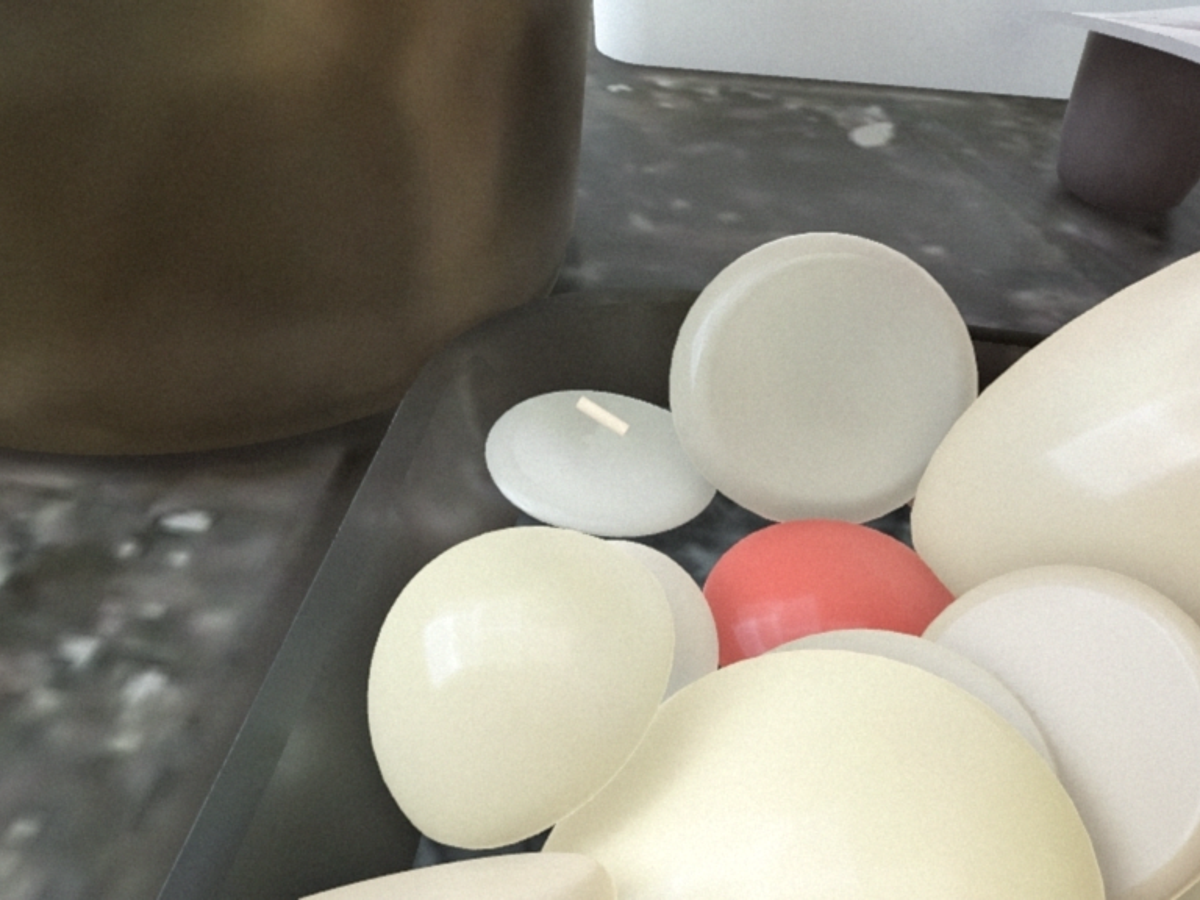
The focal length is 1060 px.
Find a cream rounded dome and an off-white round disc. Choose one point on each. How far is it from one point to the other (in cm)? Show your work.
Cream rounded dome: at (539, 660), depth ≈ 9.8 cm
Off-white round disc: at (807, 427), depth ≈ 14.5 cm
Gap across the image ≈ 4.2 cm
Depth gap = 14.5 − 9.8 = 4.7 cm
Total distance = √(gap across the image² + depth gap²) = √(4.2² + 4.7²) = 6.3 cm
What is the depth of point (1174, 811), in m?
0.097
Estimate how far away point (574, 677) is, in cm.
9.8
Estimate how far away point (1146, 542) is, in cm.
11.2
